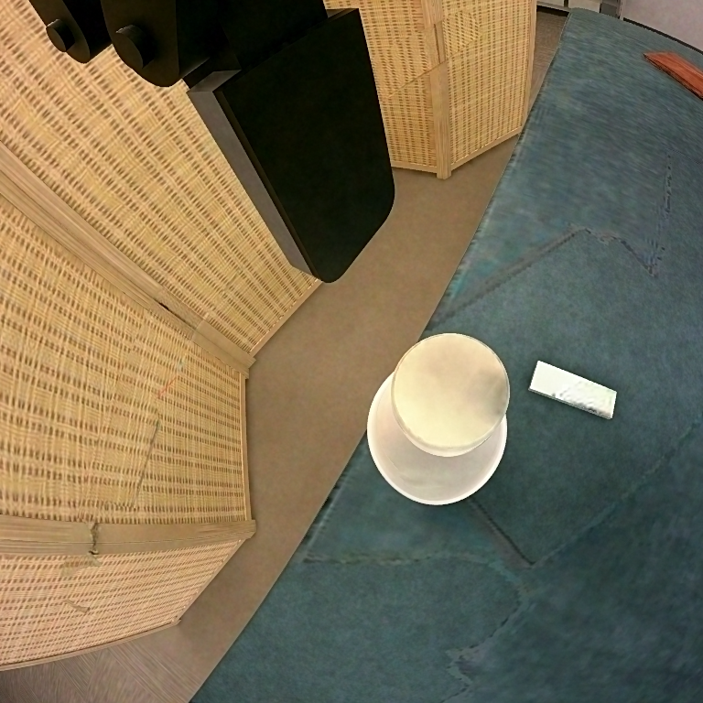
So how far away from us is the point at (207,449) in this picture? Roughly is fine.
Answer: about 0.82 m
Report the depth value at the point at (278,262). Roughly is fine.
Answer: about 0.96 m
Depth check: is the point at (147,92) in front of the point at (507,395) from the camera's point of view?
Answer: no
Which has the lower depth value, the point at (219,546) or the point at (591,406)?
Answer: the point at (591,406)
Quick one: depth of the point at (144,513)? Roughly is fine.
Answer: about 0.55 m
Find the distance between the point at (147,92) and the point at (144,513). Roughly is fine.
Answer: about 0.74 m
